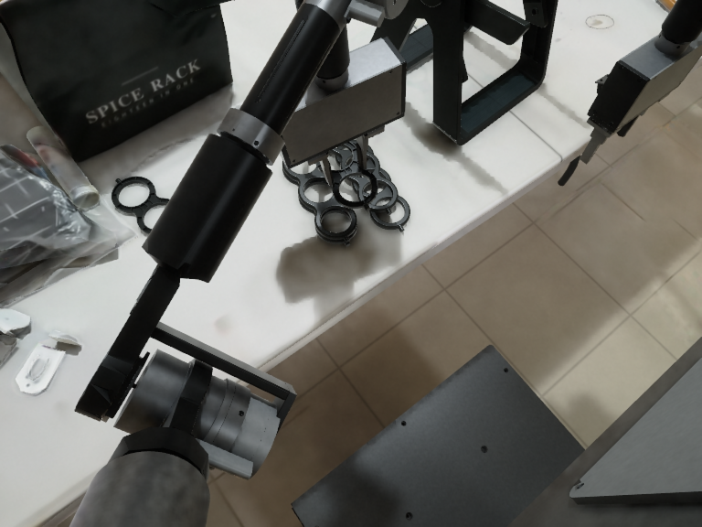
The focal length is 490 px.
Q: What's the distance between the white bracket near column 47, row 363 and pixel column 138, row 437, in centimeters?
A: 39.3 cm
Q: Would you say pixel column 378, row 211 sits under 100 cm away from the camera? True or false?
A: true
Q: Out of the white bracket near column 47, row 363 and pixel column 251, row 379, which one is the farther away?
A: the white bracket near column 47, row 363
Q: Say the depth of pixel column 478, row 512. Measure in centimeters.
A: 88.7 cm
Q: Where along the depth axis is pixel column 128, row 324, counting from the camera, in centimeters?
A: 33.2 cm
Q: does pixel column 12, row 161 sit closer to the lens than pixel column 138, row 437 does
True or false?
A: false
Q: What's the depth of pixel column 654, row 524 in this frame, in centimeters?
A: 17.4 cm
Q: Please determine how far apart pixel column 378, row 211 and pixel column 478, row 512 are. Measure in centimeters.
A: 58.2 cm
